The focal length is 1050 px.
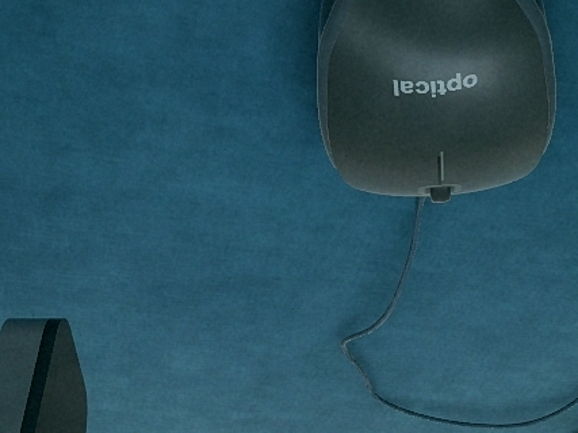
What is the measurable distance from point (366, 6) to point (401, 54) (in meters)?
0.014

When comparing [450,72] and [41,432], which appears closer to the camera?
[41,432]

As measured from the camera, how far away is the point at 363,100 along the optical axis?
0.849 ft

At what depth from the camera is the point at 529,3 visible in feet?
0.802

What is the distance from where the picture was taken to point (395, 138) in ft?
0.870

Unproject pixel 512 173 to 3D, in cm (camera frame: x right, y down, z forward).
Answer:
(6.4, -1.2, 30.1)

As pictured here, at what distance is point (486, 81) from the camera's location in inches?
9.86

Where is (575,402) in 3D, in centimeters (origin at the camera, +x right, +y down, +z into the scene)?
(13.5, 8.8, 49.4)

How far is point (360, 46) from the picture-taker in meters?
0.250

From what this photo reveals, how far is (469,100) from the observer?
0.253m

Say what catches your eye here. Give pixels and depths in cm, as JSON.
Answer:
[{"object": "black mouse", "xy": [391, 69], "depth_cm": 25.0}, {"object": "mouse cable", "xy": [387, 313], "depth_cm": 39.4}]

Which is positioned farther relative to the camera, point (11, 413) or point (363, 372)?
point (363, 372)

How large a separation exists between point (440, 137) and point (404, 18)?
0.112 feet

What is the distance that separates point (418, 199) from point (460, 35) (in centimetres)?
11.4

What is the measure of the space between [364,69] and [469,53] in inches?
0.99

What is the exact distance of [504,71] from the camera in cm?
25.0

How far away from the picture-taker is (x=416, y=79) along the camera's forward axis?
0.818ft
